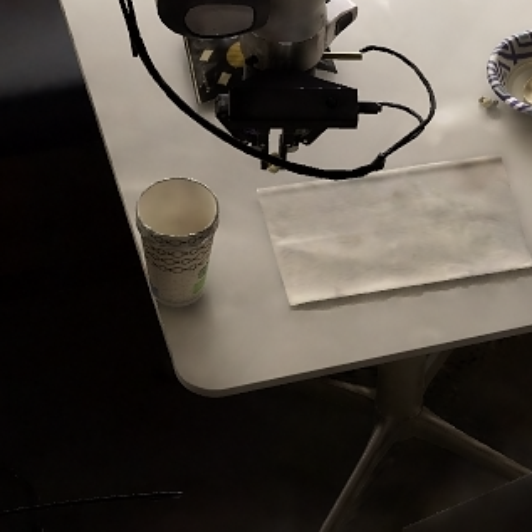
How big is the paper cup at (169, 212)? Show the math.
Real size ~ 8.9 cm
Edges: (136, 212), (219, 212)
Apparent size = 219 - 136 = 83 px
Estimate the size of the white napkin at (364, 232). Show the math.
Real size ~ 28.6 cm
Edges: (273, 247), (516, 208)
Apparent size = sqrt((516 - 273)**2 + (247 - 208)**2) = 246 px
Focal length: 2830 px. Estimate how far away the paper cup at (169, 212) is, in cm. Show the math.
Distance from the camera = focal length * real size / apparent size = 2830 * 8.9 / 83 = 303.5 cm
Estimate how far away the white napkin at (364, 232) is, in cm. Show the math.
Distance from the camera = focal length * real size / apparent size = 2830 * 28.6 / 246 = 329.0 cm
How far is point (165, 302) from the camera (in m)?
3.123
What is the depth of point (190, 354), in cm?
308.1
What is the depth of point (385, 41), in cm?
346.3
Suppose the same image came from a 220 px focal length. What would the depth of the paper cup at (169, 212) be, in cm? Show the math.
Distance from the camera = focal length * real size / apparent size = 220 * 8.9 / 83 = 23.6 cm
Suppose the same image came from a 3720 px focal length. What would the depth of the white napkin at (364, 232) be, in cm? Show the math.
Distance from the camera = focal length * real size / apparent size = 3720 * 28.6 / 246 = 432.5 cm
